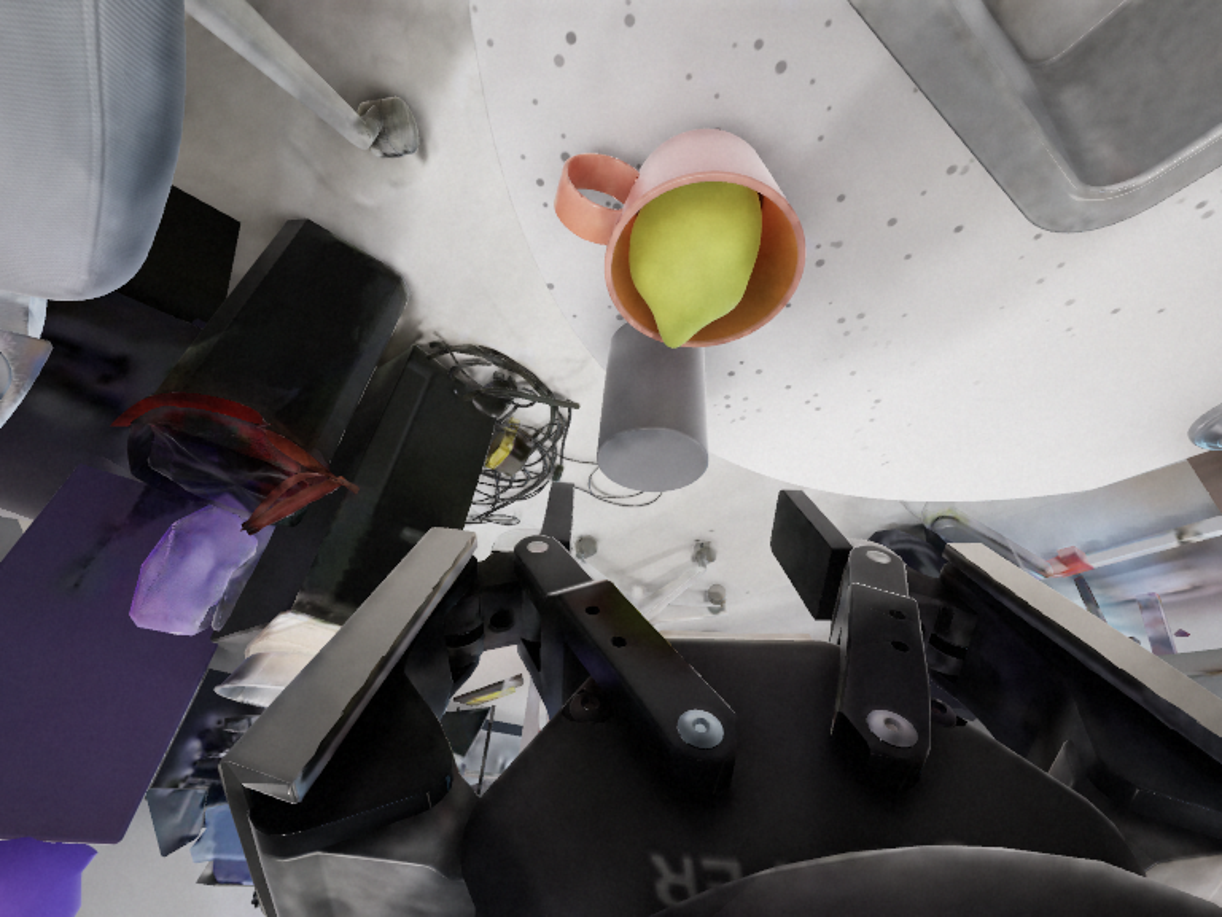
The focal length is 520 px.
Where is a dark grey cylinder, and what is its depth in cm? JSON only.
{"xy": [646, 444], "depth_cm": 19.2}
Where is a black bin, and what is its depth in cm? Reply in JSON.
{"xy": [334, 306], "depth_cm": 77.1}
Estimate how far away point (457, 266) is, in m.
0.863
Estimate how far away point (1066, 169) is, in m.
0.161
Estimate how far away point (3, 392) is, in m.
0.367
